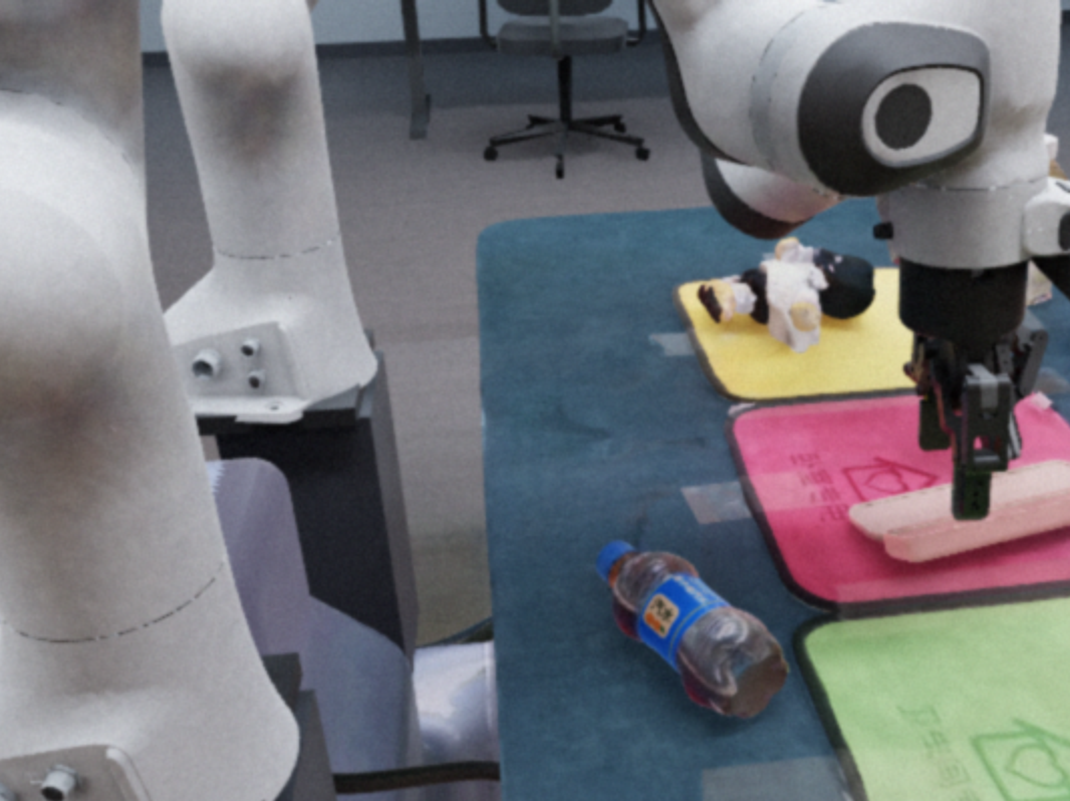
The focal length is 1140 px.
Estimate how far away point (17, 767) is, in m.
0.57
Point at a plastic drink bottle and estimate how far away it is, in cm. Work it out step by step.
Location: (709, 649)
Opposite edges: (665, 660), (723, 600)
Span in the image = √((723 - 665)² + (660 - 600)²) = 83 px
True span ≈ 5.2 cm
Distance = focal length × true span / span in the image = 1140 × 5.2 / 83 = 71.4 cm
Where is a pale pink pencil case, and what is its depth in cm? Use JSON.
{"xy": [1026, 492], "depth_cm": 87.9}
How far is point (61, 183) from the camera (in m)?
0.42
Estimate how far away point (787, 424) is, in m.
1.00
